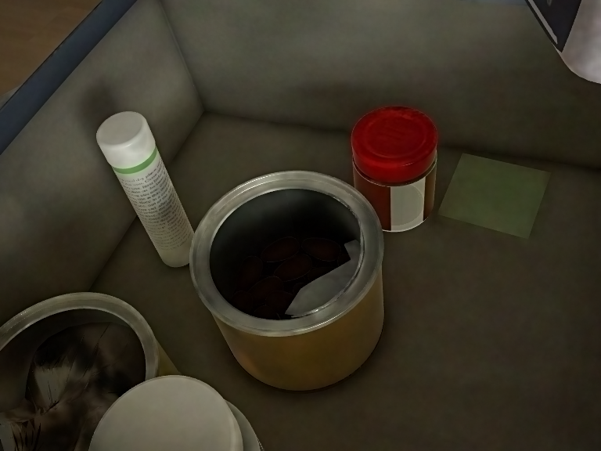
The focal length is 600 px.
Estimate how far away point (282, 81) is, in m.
0.38
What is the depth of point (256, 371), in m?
0.28
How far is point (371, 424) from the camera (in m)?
0.28
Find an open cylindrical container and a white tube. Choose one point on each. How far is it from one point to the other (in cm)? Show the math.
Open cylindrical container: at (293, 267), depth ≈ 31.1 cm
White tube: at (172, 232), depth ≈ 32.0 cm
Gap across the image ≈ 6.7 cm
Depth gap = 32.0 − 31.1 = 0.9 cm
Straight-line distance = √(gap across the image² + depth gap²) = √(6.7² + 0.9²) = 6.8 cm
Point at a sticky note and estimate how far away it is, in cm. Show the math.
Location: (476, 197)
Edges: (450, 181), (539, 205)
Apparent span = √((539 − 450)² + (205 − 181)²) = 92 px
Actual span ≈ 5.1 cm
Depth = focal length × actual span / apparent span = 600 × 5.1 / 92 = 33.3 cm
